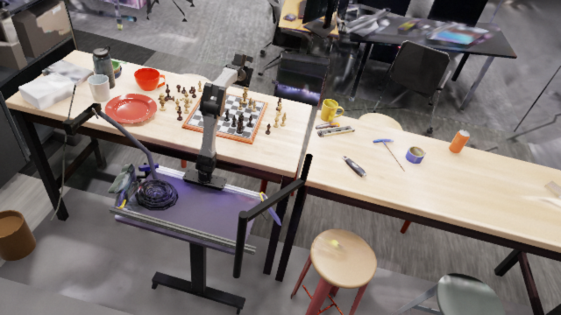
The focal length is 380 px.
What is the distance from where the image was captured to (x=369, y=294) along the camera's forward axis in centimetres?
250.2

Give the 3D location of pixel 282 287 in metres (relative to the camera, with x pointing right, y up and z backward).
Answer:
(0.014, -0.842, -2.451)

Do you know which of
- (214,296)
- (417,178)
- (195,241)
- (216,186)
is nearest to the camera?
(195,241)

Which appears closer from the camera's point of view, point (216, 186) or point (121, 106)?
point (216, 186)

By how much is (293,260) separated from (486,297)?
1186mm

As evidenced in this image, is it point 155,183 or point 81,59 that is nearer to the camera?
point 155,183

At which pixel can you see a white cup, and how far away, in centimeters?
(101, 81), 202.2 centimeters

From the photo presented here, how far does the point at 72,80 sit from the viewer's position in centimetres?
205.6

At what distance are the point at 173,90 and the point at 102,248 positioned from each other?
1.159 metres

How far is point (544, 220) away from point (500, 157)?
0.444 metres

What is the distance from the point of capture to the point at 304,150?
3466mm

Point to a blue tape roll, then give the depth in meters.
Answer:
(419, 154), 2.032 meters

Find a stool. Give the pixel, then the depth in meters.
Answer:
(451, 290), 1.896 meters

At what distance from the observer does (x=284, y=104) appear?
2.231 metres

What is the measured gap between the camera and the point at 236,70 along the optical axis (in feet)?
5.603

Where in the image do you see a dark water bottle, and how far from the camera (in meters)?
[99,63], 1.980 meters

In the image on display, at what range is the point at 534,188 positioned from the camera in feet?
6.518

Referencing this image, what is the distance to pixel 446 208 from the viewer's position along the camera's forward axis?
70.48 inches

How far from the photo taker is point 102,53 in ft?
6.457

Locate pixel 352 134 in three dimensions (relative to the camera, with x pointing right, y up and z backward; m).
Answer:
(0.403, 0.129, -2.111)

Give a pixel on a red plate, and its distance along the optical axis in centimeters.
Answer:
(134, 114), 197.2 centimeters

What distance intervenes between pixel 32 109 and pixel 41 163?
434mm
